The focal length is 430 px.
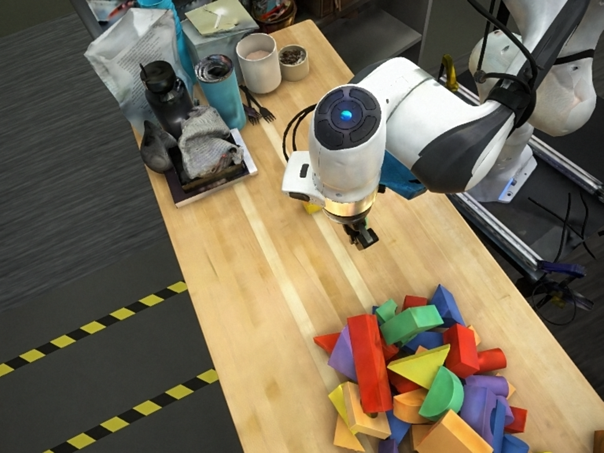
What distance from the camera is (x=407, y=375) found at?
2.242 feet

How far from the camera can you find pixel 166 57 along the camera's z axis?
1013 millimetres

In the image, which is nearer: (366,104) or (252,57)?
(366,104)

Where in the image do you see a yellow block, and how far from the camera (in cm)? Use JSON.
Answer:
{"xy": [414, 366], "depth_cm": 68.1}

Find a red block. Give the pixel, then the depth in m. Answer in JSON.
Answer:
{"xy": [360, 337], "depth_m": 0.707}

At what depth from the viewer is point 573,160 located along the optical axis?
111.8 centimetres

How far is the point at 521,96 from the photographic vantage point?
17.45 inches

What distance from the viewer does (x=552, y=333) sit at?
1.72 m

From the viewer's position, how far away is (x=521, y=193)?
42.72 inches

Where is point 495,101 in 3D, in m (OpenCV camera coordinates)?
(0.205, -0.132, 0.452)

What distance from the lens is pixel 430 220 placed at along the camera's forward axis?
36.27 inches

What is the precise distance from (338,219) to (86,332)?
171.2 centimetres

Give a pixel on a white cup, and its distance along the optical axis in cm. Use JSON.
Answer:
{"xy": [262, 73], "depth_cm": 106.9}

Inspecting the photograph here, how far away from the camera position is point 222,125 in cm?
97.0

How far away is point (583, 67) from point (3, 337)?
2.32 meters

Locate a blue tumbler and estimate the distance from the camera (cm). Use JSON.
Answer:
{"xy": [208, 68], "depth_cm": 96.3}

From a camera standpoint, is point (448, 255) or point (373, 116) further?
point (448, 255)

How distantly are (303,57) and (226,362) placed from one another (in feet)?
2.59

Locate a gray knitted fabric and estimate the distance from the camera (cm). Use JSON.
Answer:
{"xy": [201, 135], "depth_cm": 93.1}

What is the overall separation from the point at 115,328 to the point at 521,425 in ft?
5.59

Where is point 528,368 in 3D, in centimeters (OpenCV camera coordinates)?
(40.4, 25.3, 76.5)

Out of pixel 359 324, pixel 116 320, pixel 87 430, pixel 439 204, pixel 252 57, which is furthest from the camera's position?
pixel 116 320
